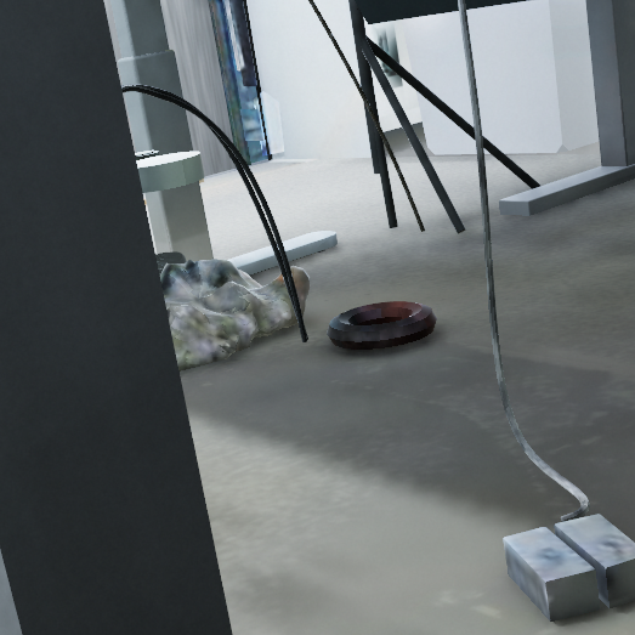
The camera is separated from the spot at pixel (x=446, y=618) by 0.820m.
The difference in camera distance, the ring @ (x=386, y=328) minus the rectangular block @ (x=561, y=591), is 0.654m.
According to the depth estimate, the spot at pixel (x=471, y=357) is 1.375m from the camera.
